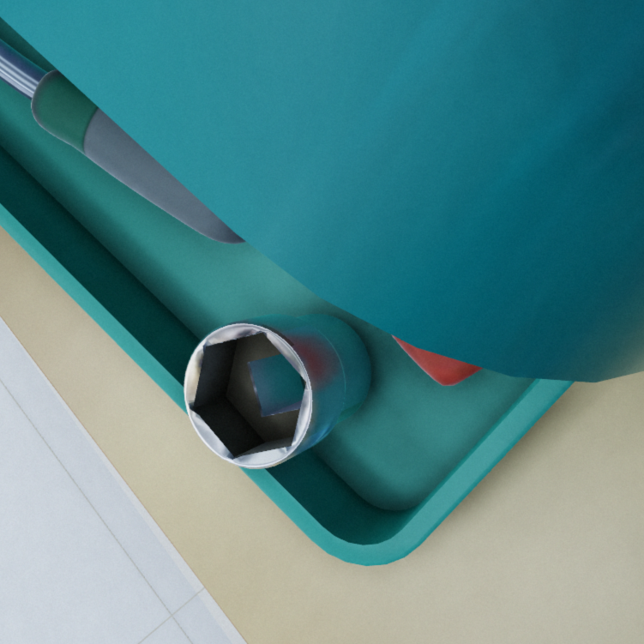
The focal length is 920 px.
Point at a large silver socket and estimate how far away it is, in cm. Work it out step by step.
Location: (253, 404)
Endpoints: (263, 315), (293, 456)
Size in the image = sqrt((293 - 263)^2 + (456 - 315)^2) = 144 px
Real size ≈ 3.0 cm
Distance = focal length * real size / size in the image = 920 * 3.0 / 144 = 19.2 cm
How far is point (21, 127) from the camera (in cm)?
25.7
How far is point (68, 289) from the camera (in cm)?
22.9
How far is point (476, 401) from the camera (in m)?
0.213
